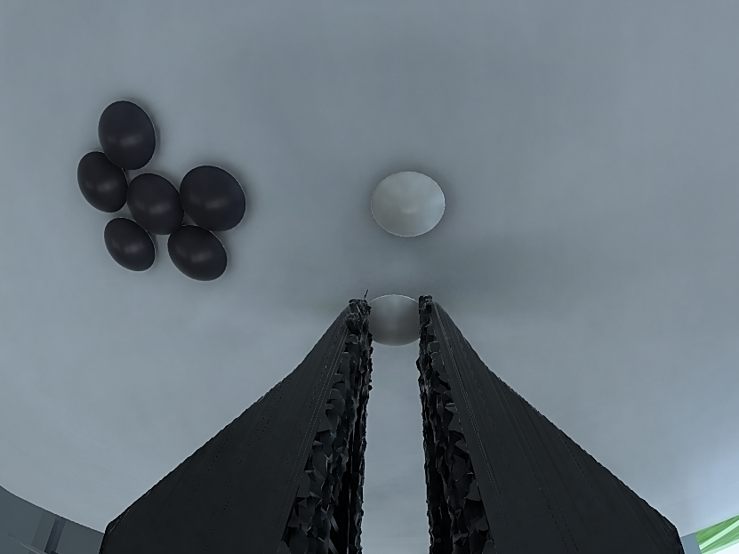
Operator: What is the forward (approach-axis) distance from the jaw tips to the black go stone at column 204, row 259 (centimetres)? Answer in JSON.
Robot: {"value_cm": 0.8}
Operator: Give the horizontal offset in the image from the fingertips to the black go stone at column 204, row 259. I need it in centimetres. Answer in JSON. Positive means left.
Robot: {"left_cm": 5.0}
